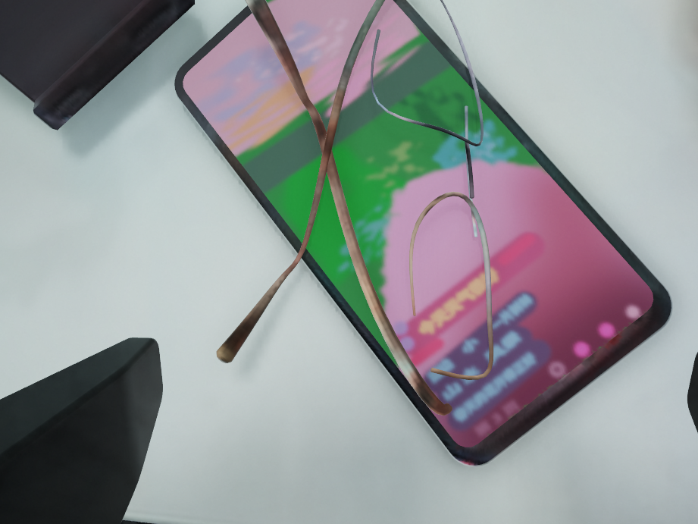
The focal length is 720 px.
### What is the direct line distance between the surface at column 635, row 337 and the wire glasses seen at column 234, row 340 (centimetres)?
11.3cm

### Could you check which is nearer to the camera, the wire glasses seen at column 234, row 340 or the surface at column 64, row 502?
the surface at column 64, row 502

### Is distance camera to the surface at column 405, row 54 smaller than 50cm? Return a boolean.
true

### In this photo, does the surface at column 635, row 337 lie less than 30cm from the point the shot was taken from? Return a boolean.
true

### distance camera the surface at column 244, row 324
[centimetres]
20.9cm

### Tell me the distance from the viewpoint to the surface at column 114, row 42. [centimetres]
23.3cm

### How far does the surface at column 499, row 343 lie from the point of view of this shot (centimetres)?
21.2cm

